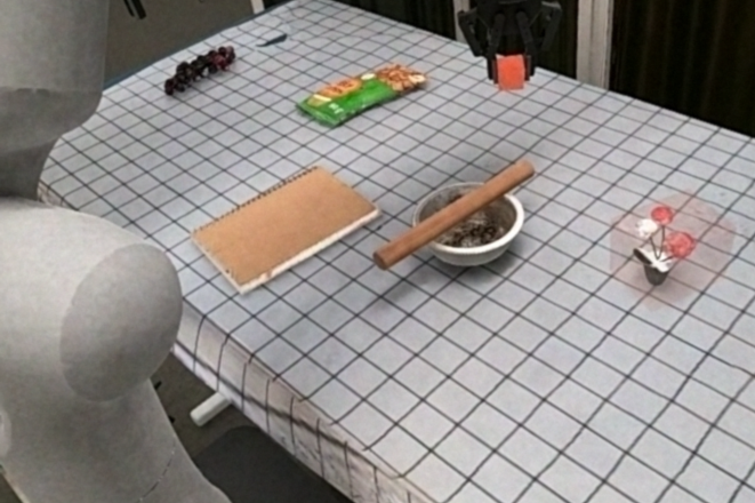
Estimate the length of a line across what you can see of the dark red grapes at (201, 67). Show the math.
Actual size ≈ 15.1 cm
Edge pixels: (163, 86), (234, 52)
Size in the image = √((234 − 163)² + (86 − 52)²) = 79 px
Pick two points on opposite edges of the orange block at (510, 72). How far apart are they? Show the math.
Actual size ≈ 4.9 cm
Edge pixels: (510, 56), (511, 90)
Size in the image = √((511 − 510)² + (90 − 56)²) = 34 px
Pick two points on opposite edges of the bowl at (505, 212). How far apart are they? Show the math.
Actual size ≈ 11.5 cm
Edge pixels: (444, 261), (522, 211)
Size in the image = √((522 − 444)² + (261 − 211)²) = 93 px
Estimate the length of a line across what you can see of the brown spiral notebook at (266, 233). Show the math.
Actual size ≈ 21.5 cm
Edge pixels: (214, 264), (349, 186)
Size in the image = √((349 − 214)² + (264 − 186)²) = 156 px
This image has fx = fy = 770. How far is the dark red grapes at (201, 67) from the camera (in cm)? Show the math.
Depth = focal length × actual size / size in the image = 770 × 15.1 / 79 = 147.2 cm
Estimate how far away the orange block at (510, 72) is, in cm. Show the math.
Depth = focal length × actual size / size in the image = 770 × 4.9 / 34 = 111.0 cm
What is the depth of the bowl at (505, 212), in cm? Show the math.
Depth = focal length × actual size / size in the image = 770 × 11.5 / 93 = 95.2 cm
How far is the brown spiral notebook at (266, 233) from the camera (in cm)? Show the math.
Depth = focal length × actual size / size in the image = 770 × 21.5 / 156 = 106.1 cm
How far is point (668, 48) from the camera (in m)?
1.521
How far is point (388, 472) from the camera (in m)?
0.737
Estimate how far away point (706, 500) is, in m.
0.687
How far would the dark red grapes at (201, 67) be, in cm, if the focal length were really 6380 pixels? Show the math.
Depth = focal length × actual size / size in the image = 6380 × 15.1 / 79 = 1219.5 cm
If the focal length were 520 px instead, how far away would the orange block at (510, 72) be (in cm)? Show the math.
Depth = focal length × actual size / size in the image = 520 × 4.9 / 34 = 74.9 cm
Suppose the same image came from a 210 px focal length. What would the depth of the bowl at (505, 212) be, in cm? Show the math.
Depth = focal length × actual size / size in the image = 210 × 11.5 / 93 = 26.0 cm
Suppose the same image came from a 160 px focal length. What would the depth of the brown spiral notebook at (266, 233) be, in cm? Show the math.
Depth = focal length × actual size / size in the image = 160 × 21.5 / 156 = 22.1 cm
